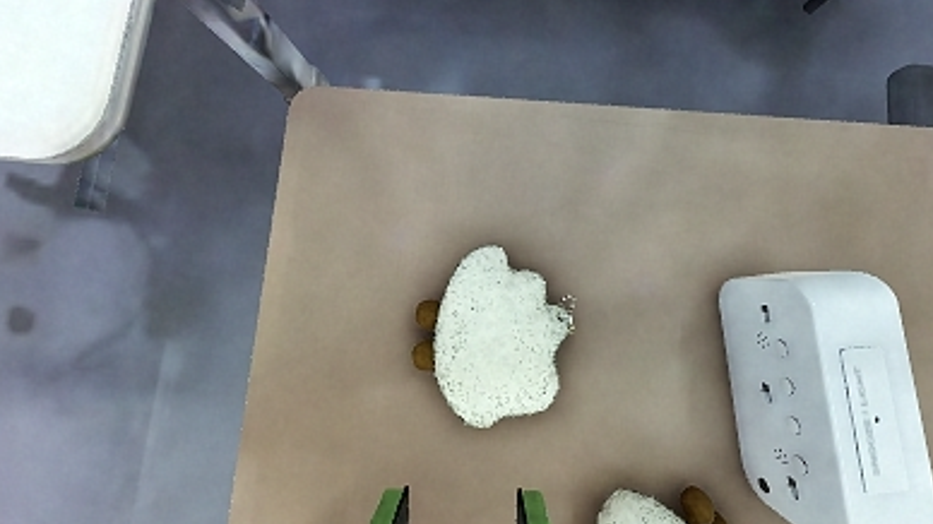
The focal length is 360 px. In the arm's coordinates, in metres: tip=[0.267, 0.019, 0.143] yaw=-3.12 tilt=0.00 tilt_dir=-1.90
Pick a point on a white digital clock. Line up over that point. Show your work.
White digital clock: at (818, 378)
Spot straight below the gripper: (473, 420)
Gap right in the image ≈ 0.170 m
Gap up in the image ≈ 0.035 m
Image right, in the arm's axes = (cos(yaw), sin(yaw)) = (cos(-3.12), sin(-3.12)) = (-1.000, -0.022)
Image up, in the arm's axes = (-sin(yaw), cos(yaw)) = (0.022, -1.000)
Move = gap right * image right + gap up * image up = 0.170 * (-1.000, -0.022) + 0.035 * (0.022, -1.000) = (-0.169, -0.039) m
Goal = tip + move = (0.267, 0.019) + (-0.169, -0.039) = (0.098, -0.020) m
Length of the move = sqrt((-0.169)^2 + (-0.039)^2) = 0.173 m
Lined up to begin with (within 0.02 m)? 0.173 >= 0.02, so no
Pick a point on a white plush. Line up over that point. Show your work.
White plush: at (489, 371)
Spot straight below the gripper: (473, 420)
Gap right in the image ≈ 0.010 m
Gap up in the image ≈ 0.031 m
Image right, in the arm's axes = (cos(yaw), sin(yaw)) = (cos(-3.12), sin(-3.12)) = (-1.000, -0.022)
Image up, in the arm's axes = (-sin(yaw), cos(yaw)) = (0.022, -1.000)
Move = gap right * image right + gap up * image up = 0.010 * (-1.000, -0.022) + 0.031 * (0.022, -1.000) = (-0.009, -0.031) m
Goal = tip + move = (0.267, 0.019) + (-0.009, -0.031) = (0.258, -0.012) m
Length of the move = sqrt((-0.009)^2 + (-0.031)^2) = 0.032 m
Lined up to begin with (within 0.02 m)? 0.032 >= 0.02, so no
